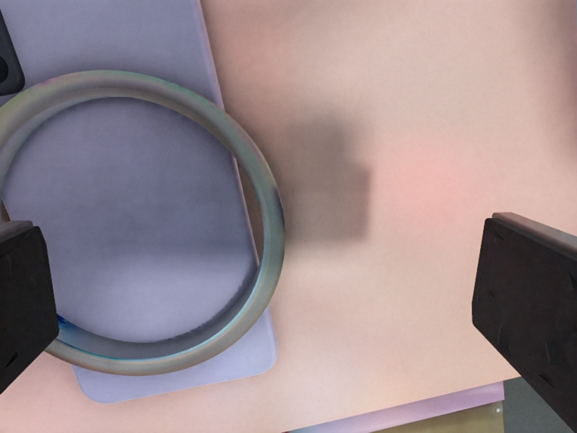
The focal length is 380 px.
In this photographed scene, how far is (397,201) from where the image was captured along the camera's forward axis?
125mm

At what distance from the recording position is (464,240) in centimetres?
12.9

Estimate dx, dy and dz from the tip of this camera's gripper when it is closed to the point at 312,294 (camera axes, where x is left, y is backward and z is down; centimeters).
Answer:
(-1.3, -5.6, 1.5)

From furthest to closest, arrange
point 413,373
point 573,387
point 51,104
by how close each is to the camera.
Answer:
point 413,373 → point 51,104 → point 573,387

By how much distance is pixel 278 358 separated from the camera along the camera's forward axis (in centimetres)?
14.1

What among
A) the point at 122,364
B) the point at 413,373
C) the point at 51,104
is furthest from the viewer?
the point at 413,373

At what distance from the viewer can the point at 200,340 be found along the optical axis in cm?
12.0

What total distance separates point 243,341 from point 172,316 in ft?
0.082

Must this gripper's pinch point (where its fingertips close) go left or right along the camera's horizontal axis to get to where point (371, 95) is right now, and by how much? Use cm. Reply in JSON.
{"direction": "right", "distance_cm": 3.0}

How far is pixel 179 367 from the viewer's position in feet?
0.396

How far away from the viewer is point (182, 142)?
11.1 centimetres

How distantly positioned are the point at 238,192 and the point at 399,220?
5.4 cm

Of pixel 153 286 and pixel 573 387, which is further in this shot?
pixel 153 286

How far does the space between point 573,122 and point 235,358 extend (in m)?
0.134

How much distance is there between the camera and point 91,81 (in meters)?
0.097

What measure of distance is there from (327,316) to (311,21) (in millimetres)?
96

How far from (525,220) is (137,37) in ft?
0.338

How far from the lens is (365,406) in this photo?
14.8 cm

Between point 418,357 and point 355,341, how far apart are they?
25 mm

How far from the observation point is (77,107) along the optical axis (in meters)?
0.107

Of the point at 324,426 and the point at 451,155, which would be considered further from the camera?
the point at 324,426

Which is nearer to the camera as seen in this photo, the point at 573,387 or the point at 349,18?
the point at 573,387

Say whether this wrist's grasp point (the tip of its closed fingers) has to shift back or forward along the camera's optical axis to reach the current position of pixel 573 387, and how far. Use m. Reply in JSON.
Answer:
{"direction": "back", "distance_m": 0.025}

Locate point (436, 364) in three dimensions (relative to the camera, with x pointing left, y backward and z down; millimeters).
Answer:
(-56, -143, 56)

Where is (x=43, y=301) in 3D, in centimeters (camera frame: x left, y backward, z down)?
(4.8, -7.4, 1.6)

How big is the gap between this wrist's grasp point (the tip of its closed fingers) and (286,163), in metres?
0.052

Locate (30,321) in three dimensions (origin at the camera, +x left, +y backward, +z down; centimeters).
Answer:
(4.7, -7.0, 1.9)
